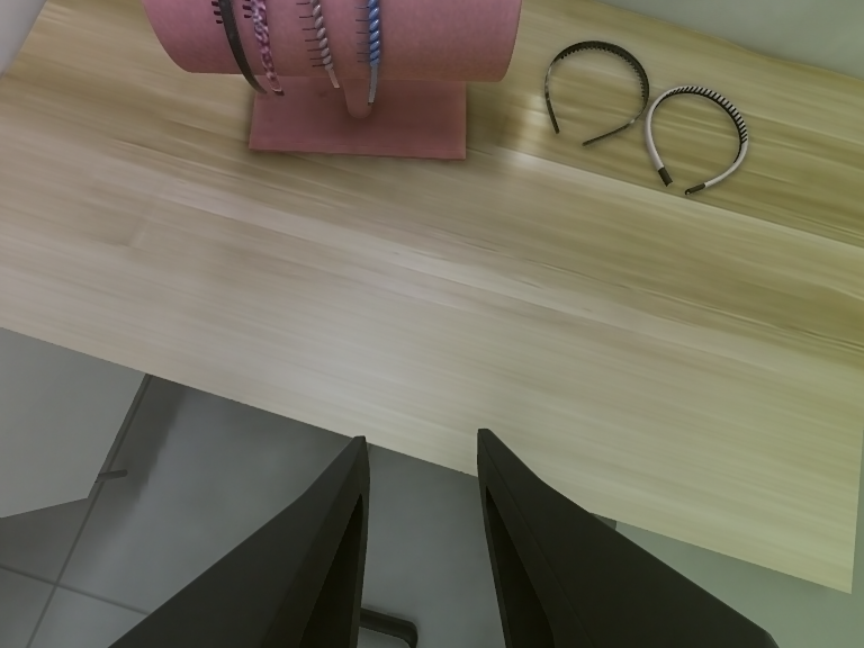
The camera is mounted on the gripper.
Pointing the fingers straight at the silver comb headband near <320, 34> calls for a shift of 68 mm left and 132 mm up.
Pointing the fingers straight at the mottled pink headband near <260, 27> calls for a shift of 111 mm left and 135 mm up.
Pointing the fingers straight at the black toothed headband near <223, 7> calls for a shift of 133 mm left and 147 mm up.
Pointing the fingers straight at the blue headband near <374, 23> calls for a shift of 27 mm left and 138 mm up.
